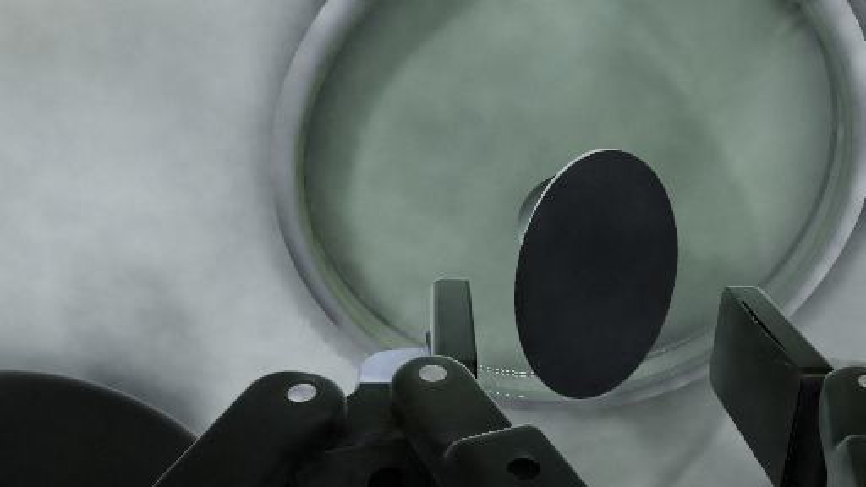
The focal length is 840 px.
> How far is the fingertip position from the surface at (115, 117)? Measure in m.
Approximately 0.132 meters
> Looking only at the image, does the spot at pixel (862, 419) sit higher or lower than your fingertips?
Lower
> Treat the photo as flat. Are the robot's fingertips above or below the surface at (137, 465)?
Above
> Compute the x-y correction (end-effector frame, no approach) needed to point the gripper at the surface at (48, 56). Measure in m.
Left by 0.127 meters and up by 0.044 meters
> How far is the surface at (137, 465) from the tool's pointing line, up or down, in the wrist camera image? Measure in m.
Down by 0.069 meters
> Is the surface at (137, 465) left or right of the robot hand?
Left
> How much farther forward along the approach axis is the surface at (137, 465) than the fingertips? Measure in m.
Approximately 0.047 meters
